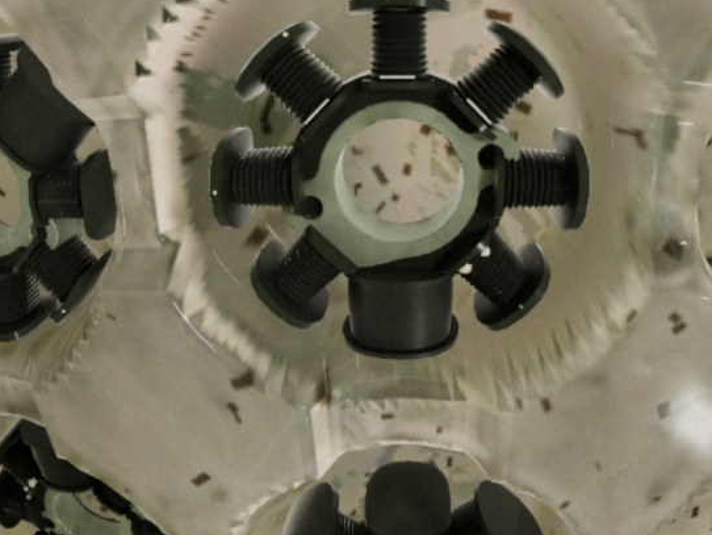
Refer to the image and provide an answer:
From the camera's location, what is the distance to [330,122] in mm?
132

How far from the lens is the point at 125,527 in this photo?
0.193 meters

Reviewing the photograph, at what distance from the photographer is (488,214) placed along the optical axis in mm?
137

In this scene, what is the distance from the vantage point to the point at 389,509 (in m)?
0.146

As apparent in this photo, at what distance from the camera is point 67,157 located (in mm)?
147

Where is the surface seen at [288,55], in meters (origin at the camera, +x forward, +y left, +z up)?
(0.125, 0.015, 0.045)

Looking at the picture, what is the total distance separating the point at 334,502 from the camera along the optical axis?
0.157 metres

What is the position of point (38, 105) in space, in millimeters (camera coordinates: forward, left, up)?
(130, 77, 38)

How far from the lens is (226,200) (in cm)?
13.5

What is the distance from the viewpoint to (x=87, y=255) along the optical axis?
0.162m

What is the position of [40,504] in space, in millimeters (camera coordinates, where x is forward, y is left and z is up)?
(196, 119, -87)

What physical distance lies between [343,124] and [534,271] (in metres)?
0.056

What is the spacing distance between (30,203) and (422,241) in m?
0.099

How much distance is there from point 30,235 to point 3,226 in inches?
0.92

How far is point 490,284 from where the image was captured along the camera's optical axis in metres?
0.138
